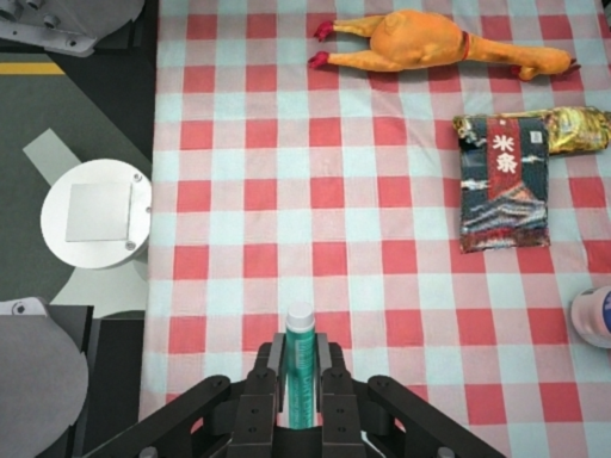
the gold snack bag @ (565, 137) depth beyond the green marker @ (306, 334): 27.1 cm
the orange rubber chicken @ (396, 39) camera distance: 45.2 cm
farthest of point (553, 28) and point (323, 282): Point (553, 28)
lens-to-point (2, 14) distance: 46.0 cm
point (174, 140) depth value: 47.8 cm
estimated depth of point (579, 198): 46.4 cm
